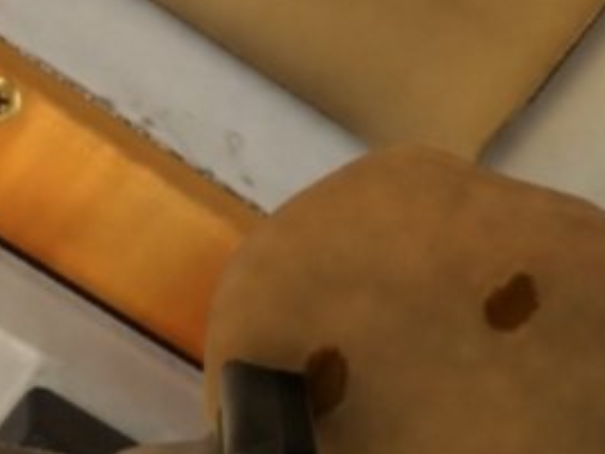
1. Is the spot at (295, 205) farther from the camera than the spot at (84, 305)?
No
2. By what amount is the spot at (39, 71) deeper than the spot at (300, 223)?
The spot at (39, 71) is 0.090 meters farther back.
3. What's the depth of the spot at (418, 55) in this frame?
About 0.336 meters.
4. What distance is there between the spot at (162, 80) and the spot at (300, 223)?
Roughly 0.132 meters in a straight line.
